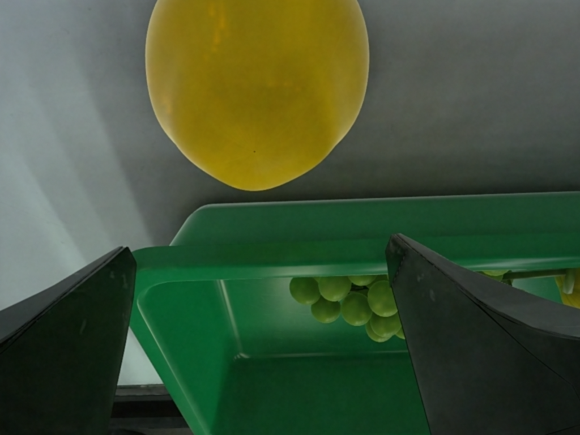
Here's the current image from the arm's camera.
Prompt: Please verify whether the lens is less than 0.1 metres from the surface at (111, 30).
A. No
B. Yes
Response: A

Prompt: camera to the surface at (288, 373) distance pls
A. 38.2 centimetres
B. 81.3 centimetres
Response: A

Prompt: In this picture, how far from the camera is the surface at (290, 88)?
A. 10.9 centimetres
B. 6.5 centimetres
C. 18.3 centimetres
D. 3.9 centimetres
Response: A

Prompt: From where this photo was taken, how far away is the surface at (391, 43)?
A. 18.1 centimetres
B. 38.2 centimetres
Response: A

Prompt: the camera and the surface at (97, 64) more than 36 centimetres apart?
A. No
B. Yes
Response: A

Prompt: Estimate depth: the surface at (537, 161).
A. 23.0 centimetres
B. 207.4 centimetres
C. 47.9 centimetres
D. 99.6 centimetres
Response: A

